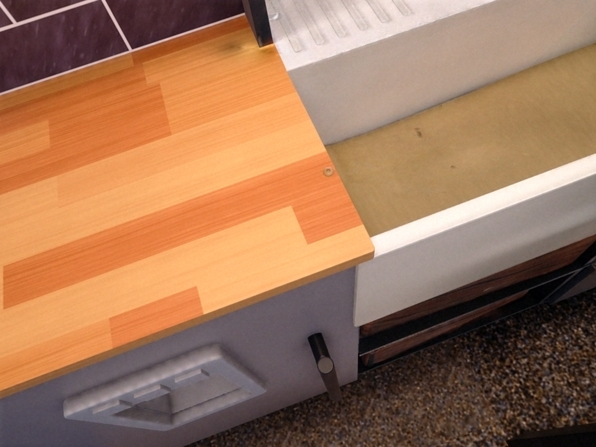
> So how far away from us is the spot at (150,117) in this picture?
0.318 meters.
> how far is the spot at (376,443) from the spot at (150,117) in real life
0.593 meters.
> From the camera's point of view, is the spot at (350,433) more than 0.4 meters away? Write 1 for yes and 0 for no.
1
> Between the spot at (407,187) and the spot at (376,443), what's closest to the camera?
The spot at (407,187).
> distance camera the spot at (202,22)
0.356 meters.
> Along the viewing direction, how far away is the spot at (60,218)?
0.284 meters.
